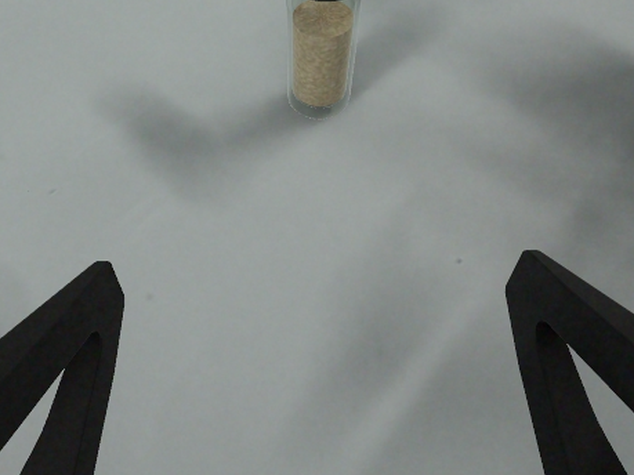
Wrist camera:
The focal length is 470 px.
The seasoning shaker bottle at (312, 37) — depth (mm)?

236 mm.

How far away does the surface at (507, 17) sit from the point where this was shot (mm)?

342 mm.

closest to cam between the surface at (46, 116) and the surface at (326, 315)?

The surface at (326, 315).

How far from the surface at (507, 17) is the seasoning shaker bottle at (312, 37) (mm)?

182 mm.

